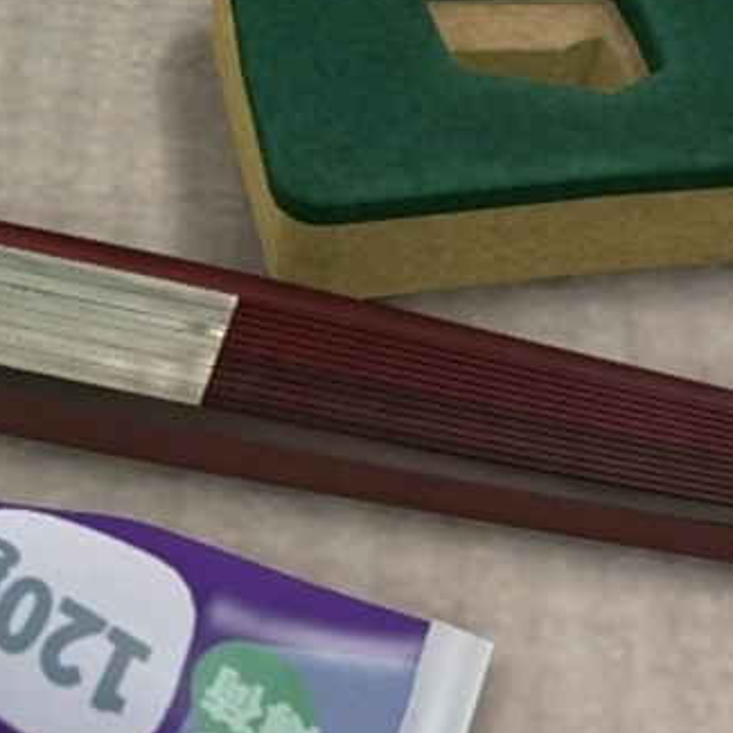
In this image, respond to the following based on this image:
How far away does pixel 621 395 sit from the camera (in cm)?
21.6

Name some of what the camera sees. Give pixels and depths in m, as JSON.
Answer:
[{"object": "purple toothpaste tube", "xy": [271, 731], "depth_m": 0.185}, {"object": "yellow green sponge", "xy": [366, 159], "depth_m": 0.214}]

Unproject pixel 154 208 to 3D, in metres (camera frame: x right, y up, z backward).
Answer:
(-0.038, 0.028, -0.245)

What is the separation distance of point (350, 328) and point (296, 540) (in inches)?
1.36

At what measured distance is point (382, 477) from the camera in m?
0.208

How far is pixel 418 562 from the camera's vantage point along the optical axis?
21.5 centimetres

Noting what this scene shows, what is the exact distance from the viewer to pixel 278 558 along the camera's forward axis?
21.3cm

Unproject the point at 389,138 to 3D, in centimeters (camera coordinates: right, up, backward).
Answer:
(0.4, 3.6, -21.6)

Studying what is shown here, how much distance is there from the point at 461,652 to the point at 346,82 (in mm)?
92

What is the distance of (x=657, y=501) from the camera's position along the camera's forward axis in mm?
207

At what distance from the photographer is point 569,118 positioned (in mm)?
222

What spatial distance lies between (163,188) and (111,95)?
2.4 cm

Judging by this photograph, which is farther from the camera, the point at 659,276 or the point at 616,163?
the point at 659,276

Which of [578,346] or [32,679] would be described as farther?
[578,346]

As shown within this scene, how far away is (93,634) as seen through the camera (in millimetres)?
183

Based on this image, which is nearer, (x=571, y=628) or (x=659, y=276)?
(x=571, y=628)

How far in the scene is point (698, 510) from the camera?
0.207 metres

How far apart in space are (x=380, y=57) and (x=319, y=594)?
0.089m
